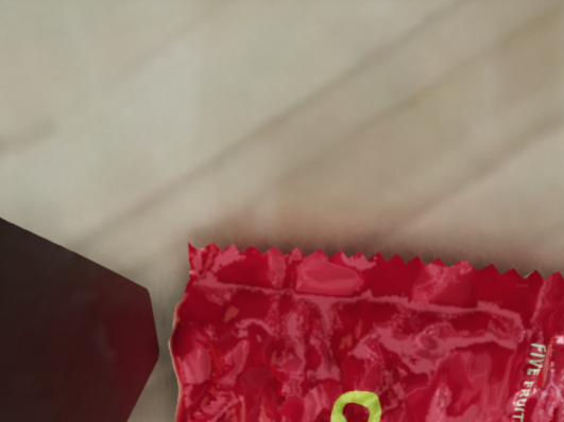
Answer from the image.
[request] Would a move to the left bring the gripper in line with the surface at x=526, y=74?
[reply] no
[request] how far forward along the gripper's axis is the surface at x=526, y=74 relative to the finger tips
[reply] I'd say 0.019 meters.
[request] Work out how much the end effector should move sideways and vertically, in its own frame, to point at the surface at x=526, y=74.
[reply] The gripper should go 0.018 meters to the right and 0.032 meters up.
